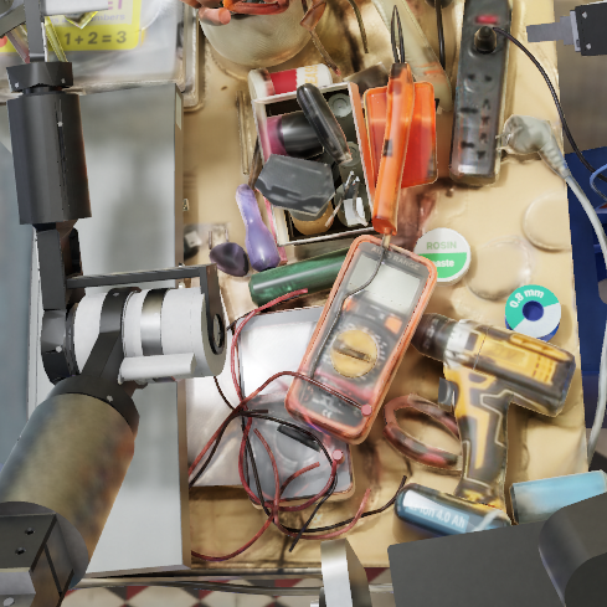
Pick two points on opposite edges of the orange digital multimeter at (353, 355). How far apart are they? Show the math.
Real size ≈ 19.5 cm
Edges: (319, 431), (402, 248)
Size in pixels = √((402 − 319)² + (431 − 248)²) = 201 px
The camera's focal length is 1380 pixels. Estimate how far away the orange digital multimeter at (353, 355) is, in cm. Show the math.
Distance = focal length × real size ÷ size in pixels = 1380 × 19.5 ÷ 201 = 133.9 cm
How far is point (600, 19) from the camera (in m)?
1.151
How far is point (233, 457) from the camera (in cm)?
136.5
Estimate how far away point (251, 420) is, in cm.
134.3
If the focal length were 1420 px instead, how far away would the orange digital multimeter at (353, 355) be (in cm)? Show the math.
Distance = focal length × real size ÷ size in pixels = 1420 × 19.5 ÷ 201 = 137.8 cm
